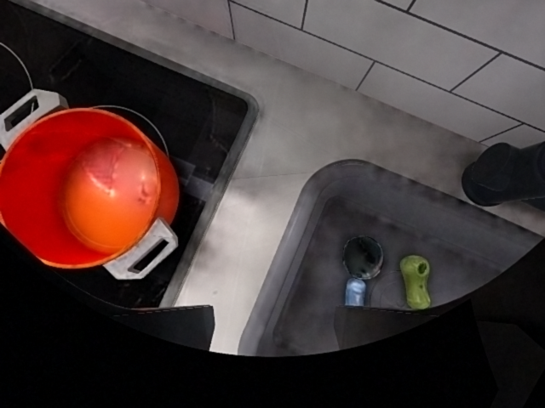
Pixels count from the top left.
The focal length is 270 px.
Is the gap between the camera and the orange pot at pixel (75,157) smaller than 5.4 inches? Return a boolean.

False

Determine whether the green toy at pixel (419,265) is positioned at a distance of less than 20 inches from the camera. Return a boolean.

True

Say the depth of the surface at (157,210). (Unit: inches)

5.6 inches.

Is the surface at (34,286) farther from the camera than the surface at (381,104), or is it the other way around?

The surface at (381,104).

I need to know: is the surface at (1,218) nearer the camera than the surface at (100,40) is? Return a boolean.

True

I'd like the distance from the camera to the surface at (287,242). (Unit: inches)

7.0 inches.

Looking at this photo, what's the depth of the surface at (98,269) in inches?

6.9 inches.

